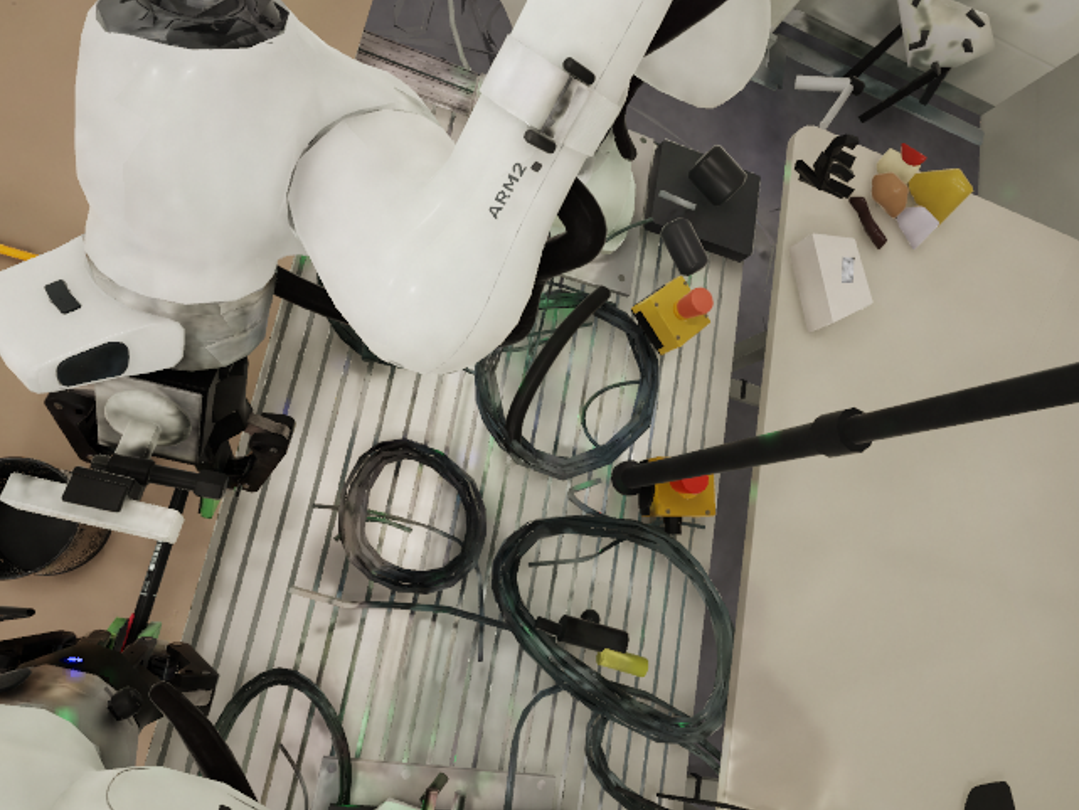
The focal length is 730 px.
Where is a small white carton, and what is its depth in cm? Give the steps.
Location: (835, 297)
Opposite edges: (816, 234), (841, 319)
Size in pixels = sqrt((841 - 816)^2 + (319 - 234)^2) = 89 px
True size ≈ 11.7 cm
Distance = focal length * true size / size in pixels = 730 * 11.7 / 89 = 96.0 cm
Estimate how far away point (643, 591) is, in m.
0.896
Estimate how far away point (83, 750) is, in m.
0.306
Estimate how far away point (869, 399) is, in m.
0.999
